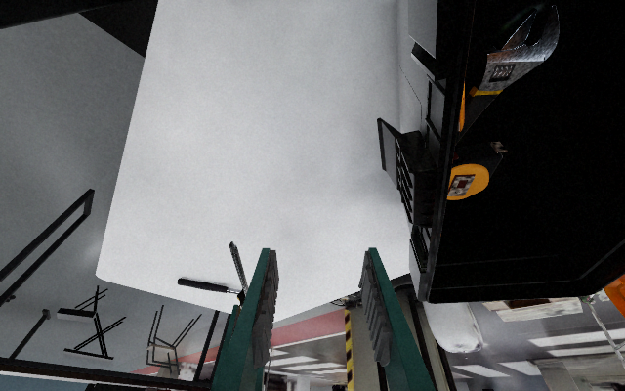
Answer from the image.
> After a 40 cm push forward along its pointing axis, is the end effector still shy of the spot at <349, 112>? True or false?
false
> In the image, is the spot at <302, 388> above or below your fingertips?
In the image, the spot at <302, 388> is below the fingertips.
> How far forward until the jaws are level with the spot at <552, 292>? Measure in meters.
The spot at <552, 292>: 0.069 m.
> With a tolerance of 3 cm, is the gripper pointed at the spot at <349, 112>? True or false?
false
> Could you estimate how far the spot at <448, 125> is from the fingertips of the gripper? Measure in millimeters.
99 mm from the fingertips.
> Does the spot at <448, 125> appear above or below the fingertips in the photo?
In the photo, the spot at <448, 125> is above the fingertips.
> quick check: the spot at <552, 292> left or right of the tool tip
Going by the photo, right.
